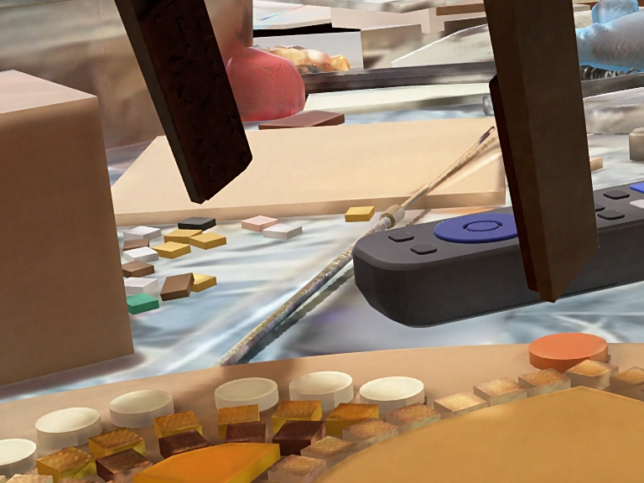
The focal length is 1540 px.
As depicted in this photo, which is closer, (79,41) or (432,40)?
(79,41)

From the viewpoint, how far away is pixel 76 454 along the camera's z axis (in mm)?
335

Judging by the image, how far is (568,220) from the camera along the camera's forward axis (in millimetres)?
326

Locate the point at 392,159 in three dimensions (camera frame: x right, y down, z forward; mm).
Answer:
(28, -33, 616)

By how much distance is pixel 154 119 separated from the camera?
0.72m

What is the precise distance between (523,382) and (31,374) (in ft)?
0.47

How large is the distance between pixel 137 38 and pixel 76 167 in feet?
0.20

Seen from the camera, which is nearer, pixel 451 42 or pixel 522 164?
pixel 522 164

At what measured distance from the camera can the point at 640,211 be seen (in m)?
0.45

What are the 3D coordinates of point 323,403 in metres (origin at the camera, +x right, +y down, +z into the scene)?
(0.000, 0.037, 0.354)

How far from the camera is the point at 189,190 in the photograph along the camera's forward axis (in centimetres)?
39.1

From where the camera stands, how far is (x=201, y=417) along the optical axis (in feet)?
1.17

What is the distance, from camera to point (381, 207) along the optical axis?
0.56m

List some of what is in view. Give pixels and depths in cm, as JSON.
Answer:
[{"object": "loose chip", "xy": [246, 225], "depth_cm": 55.2}, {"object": "thin skewer", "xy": [241, 348], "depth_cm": 41.7}, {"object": "black remote control", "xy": [470, 266], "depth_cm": 42.0}]

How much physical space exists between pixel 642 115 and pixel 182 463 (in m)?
0.37

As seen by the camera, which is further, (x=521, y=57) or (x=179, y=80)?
(x=179, y=80)

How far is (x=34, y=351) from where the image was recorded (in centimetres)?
41.9

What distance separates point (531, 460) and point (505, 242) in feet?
0.42
